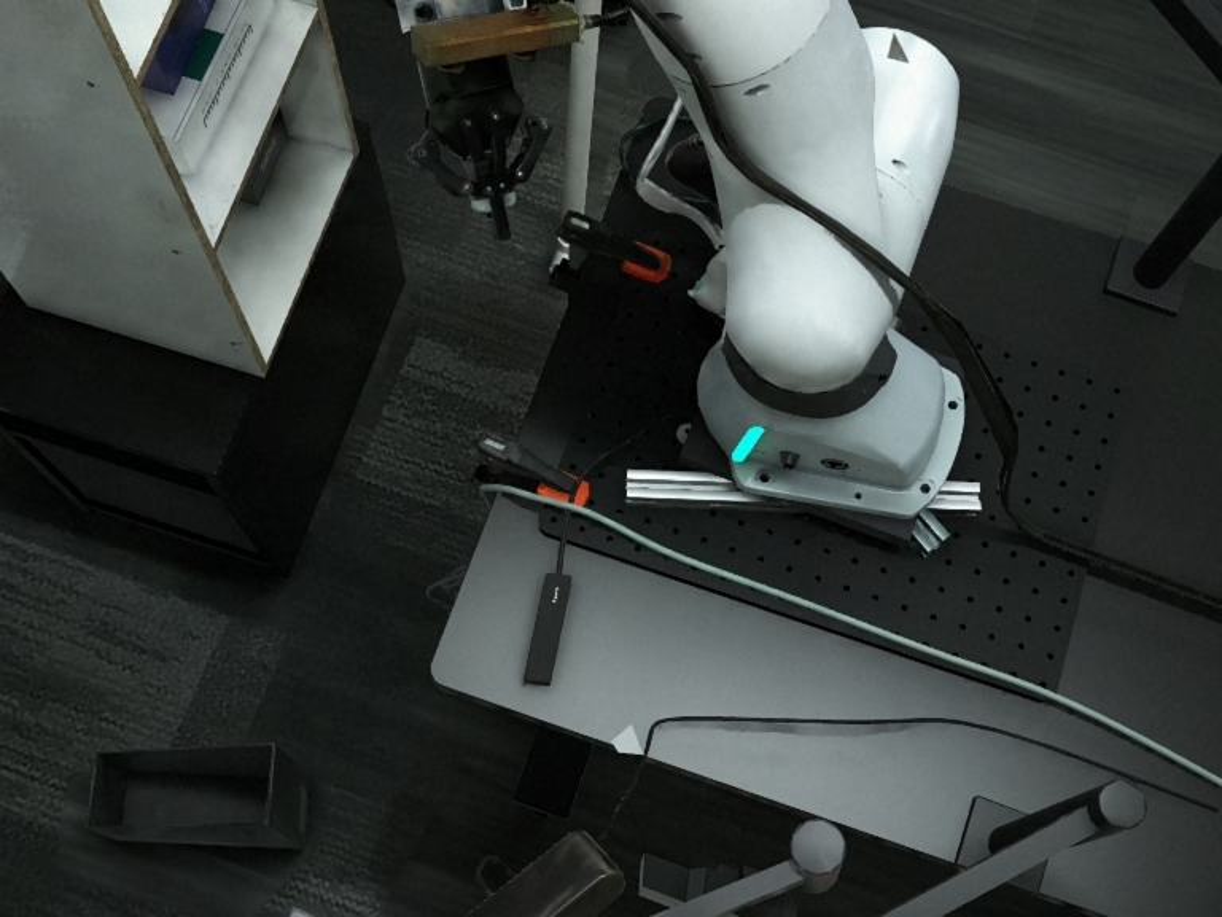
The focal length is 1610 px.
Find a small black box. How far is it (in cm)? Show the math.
Pixel: (261, 174)
Endpoints: (248, 203), (284, 119)
Span in pixels = √((284 - 248)² + (203 - 119)²) = 91 px
Real span ≈ 10.9 cm
Distance from the camera = focal length · real span / span in pixels = 1610 · 10.9 / 91 = 192.8 cm
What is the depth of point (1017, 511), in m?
1.392
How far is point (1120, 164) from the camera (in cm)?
253.9
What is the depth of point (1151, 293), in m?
1.469
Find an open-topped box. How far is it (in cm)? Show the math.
Pixel: (179, 788)
Endpoints: (90, 786), (309, 796)
Span in pixels = √((309 - 90)² + (796 - 786)²) = 219 px
Real span ≈ 27.6 cm
Distance from the camera = focal length · real span / span in pixels = 1610 · 27.6 / 219 = 202.9 cm
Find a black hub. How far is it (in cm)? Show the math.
Pixel: (540, 677)
Endpoints: (536, 684), (559, 575)
Span in pixels = √((559 - 536)² + (684 - 575)²) = 111 px
Real span ≈ 9.4 cm
Distance from the camera = focal length · real span / span in pixels = 1610 · 9.4 / 111 = 136.3 cm
